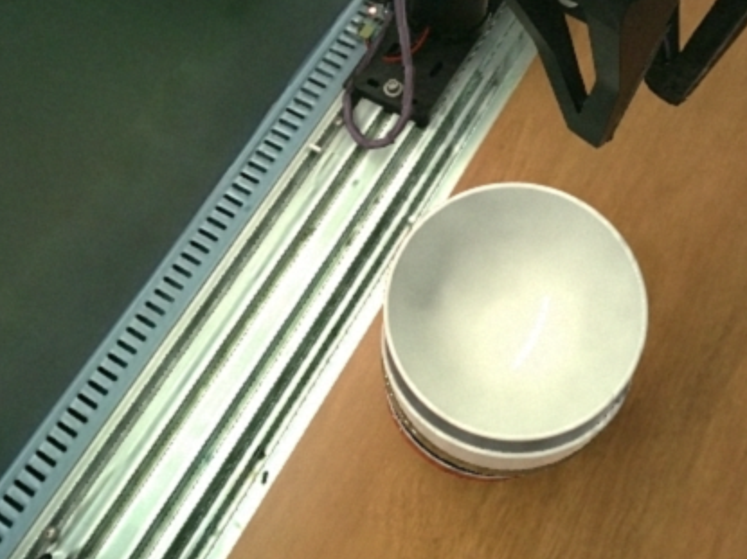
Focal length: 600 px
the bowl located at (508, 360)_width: 0.12 metres
